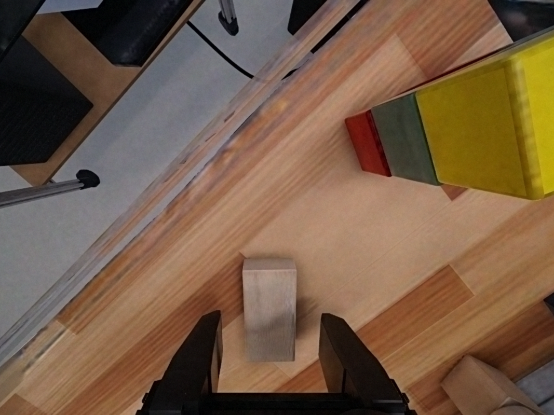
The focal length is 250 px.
How much distance lies between the natural wood cube seen at (465, 381) and the spot at pixel (384, 371), point to point? Tell me briefly. Best guess: 113 millimeters.
Range to the natural wood cube seen at (465, 381)? Tell me briefly. 162 millimeters.
Depth estimate for the rectangular wooden block seen at (279, 343), please. Answer in a sentence. It's roughly 142 millimeters from the lens.
camera distance: the spot at pixel (467, 171) less than the spot at pixel (447, 33)? Yes.
Estimate how far from the lens the spot at pixel (108, 408) is. Tell me briefly. Approximately 165 millimeters.
